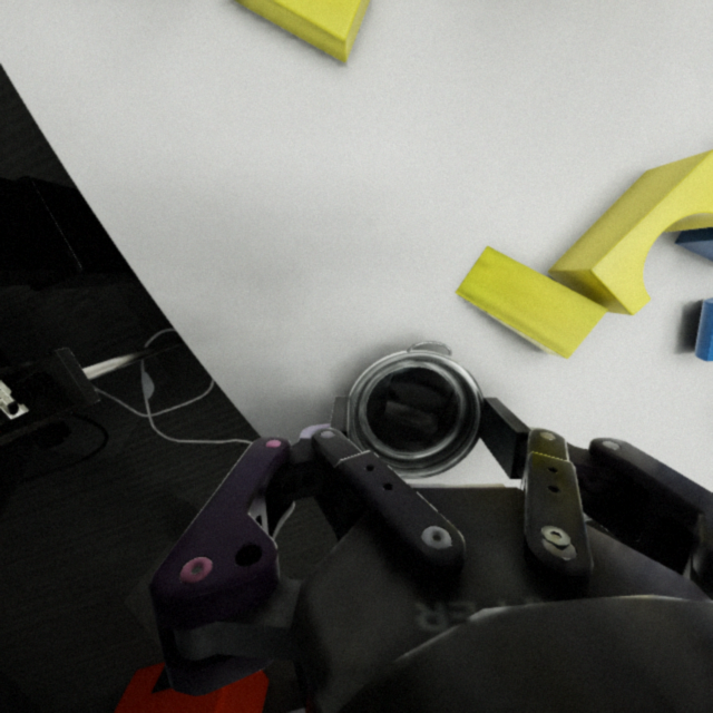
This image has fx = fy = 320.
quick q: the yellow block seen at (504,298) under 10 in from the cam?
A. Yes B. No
A.

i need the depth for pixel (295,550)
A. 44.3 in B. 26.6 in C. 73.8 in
A.

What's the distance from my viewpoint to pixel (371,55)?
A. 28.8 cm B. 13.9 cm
B.

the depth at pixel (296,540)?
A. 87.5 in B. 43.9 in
B.

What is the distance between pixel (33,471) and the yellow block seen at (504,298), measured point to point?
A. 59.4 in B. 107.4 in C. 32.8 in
A.

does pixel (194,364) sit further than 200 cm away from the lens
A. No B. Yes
A.

